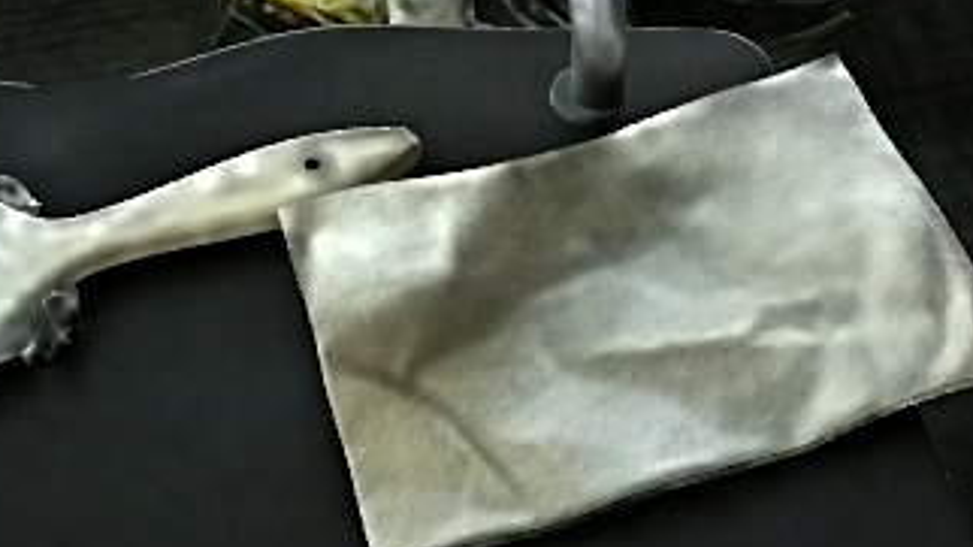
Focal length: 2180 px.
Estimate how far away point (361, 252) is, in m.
0.540
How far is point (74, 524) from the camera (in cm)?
52.5
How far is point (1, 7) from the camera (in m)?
1.628
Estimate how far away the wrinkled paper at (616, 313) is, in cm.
53.7
